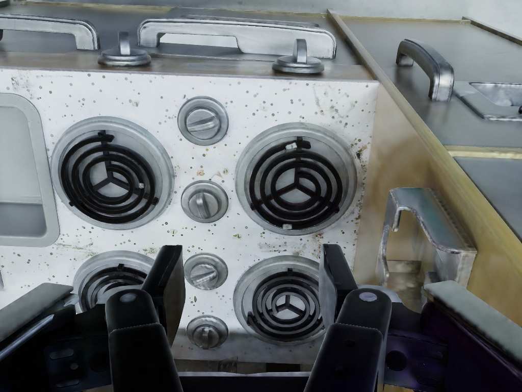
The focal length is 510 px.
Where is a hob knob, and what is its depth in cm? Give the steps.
Position in the image: (203, 205)
Opposite edges: (190, 198), (217, 211)
Span in pixels = √((217 − 190)² + (211 − 198)²) = 30 px
Physical span ≈ 3.4 cm
Depth = focal length × physical span ÷ span in pixels = 510 × 3.4 ÷ 30 = 57.8 cm
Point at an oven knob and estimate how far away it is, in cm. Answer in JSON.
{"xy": [116, 53], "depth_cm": 54.4}
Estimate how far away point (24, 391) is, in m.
0.116
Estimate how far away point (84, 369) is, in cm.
12.6
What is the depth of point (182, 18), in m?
0.618
